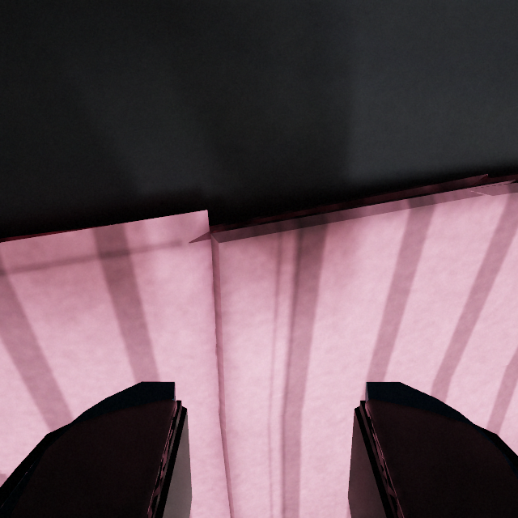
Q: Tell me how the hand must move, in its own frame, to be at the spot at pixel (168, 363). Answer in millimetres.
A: left 26 mm, then down 15 mm, then forward 46 mm
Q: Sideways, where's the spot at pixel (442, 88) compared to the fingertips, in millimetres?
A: right 37 mm
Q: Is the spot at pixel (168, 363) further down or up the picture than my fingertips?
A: up
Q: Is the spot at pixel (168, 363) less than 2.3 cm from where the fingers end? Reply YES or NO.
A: NO
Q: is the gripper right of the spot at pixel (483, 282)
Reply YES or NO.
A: NO
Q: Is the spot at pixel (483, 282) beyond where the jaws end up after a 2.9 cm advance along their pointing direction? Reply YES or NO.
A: YES
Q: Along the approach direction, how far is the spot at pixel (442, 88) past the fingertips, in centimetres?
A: 4.2 cm
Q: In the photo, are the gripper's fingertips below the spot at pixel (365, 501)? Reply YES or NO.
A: NO
